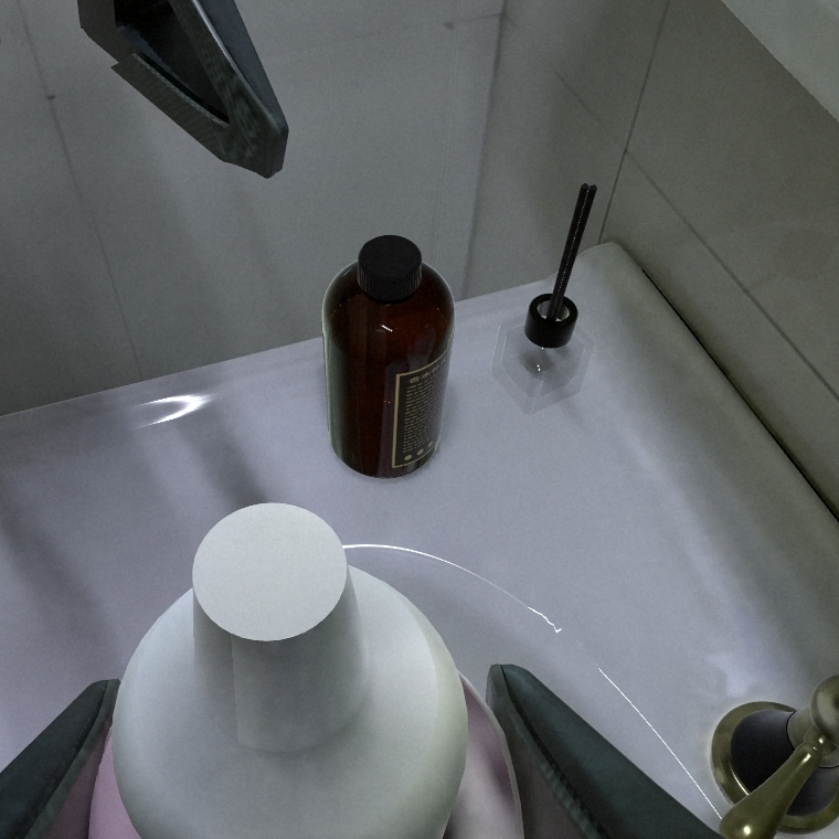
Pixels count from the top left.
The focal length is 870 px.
check: width of the black bottle cap at pixel (396, 262) < 6.8 centimeters? Return JSON.

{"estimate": true}

What is the depth value of the black bottle cap at pixel (396, 262), in centimetres? Return JSON.

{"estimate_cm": 42.3}

Of the brown glass refill bottle at pixel (383, 409) and the tap lever, which sits deeper in the scene? Return JSON.

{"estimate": "brown glass refill bottle"}

What's the depth to the small clear glass diffuser bottle at pixel (552, 348), in centimetres? Return JSON.

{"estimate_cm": 52.6}

